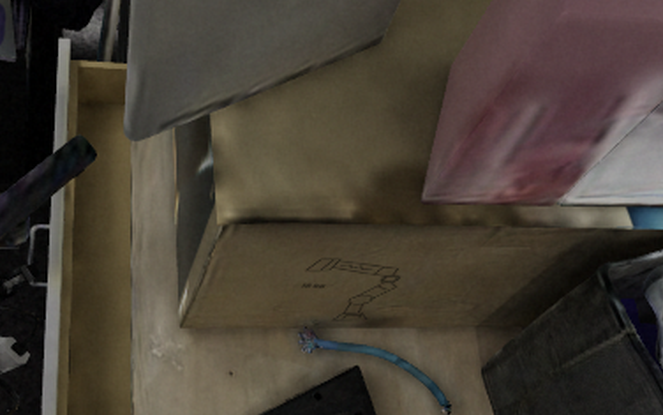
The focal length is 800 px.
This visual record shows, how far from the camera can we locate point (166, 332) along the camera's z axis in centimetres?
105.3

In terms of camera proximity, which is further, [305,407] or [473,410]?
[473,410]

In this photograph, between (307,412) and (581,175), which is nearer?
(581,175)

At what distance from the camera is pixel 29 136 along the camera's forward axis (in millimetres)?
1977

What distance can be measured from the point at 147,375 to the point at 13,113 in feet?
2.809

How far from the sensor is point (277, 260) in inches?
35.82

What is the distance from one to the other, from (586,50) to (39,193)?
0.519 m

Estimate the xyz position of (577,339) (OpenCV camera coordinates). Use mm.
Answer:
(284, 154, 951)

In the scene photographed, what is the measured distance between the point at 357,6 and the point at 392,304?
405mm

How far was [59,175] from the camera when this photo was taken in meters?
0.791

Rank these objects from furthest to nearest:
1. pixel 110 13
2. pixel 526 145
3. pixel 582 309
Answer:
pixel 110 13
pixel 582 309
pixel 526 145

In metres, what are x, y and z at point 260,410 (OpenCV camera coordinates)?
(-0.094, 0.266, 1.033)

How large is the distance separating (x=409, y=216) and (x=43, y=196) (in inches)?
14.83

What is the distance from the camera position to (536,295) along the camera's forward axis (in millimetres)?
1105

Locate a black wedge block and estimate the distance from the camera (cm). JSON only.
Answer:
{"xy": [341, 408], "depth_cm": 102.3}

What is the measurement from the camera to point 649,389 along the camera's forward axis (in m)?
0.866

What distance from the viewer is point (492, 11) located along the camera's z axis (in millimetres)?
860

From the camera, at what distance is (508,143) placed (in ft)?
2.536

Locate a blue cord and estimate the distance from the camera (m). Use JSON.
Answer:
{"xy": [314, 343], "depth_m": 1.091}
